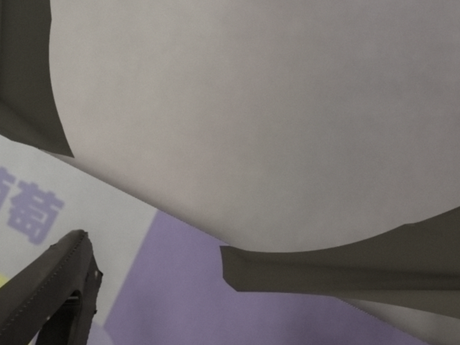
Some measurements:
Input: How much does the wrist need to advance for the fingertips to be even with the spot at pixel (103, 205)? [cm] A rough figure will do. Leave out the unit.
Output: 4
Input: Work out how far left or right the spot at pixel (103, 205) is from the claw. [cm] A rough figure will do. Leave out the unit. Use signs: + is right.
Output: -6
Input: Am I, at my fingertips, closer than 6.3 cm to the spot at pixel (221, 310)?
Output: Yes.
